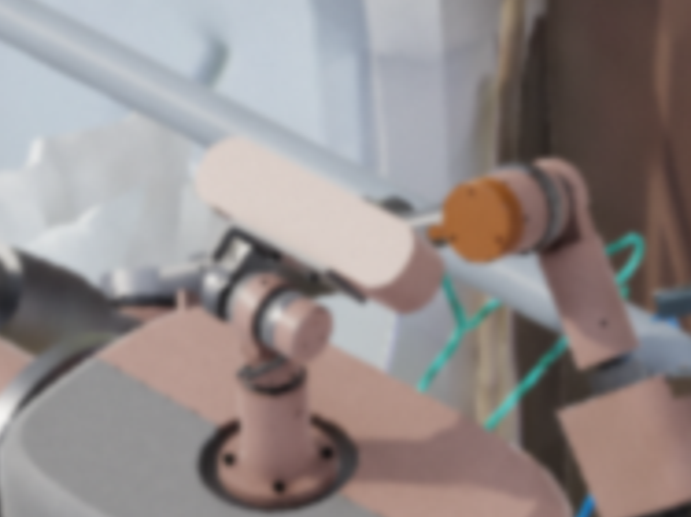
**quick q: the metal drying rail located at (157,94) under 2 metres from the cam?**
Nope

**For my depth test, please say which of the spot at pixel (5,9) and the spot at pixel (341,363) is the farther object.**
The spot at pixel (5,9)

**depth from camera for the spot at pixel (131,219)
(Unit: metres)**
Around 3.83 metres

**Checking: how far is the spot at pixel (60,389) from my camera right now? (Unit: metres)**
Around 2.97 metres

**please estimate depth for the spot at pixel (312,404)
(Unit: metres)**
Around 2.95 metres

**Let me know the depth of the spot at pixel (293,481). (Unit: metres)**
Around 2.90 metres

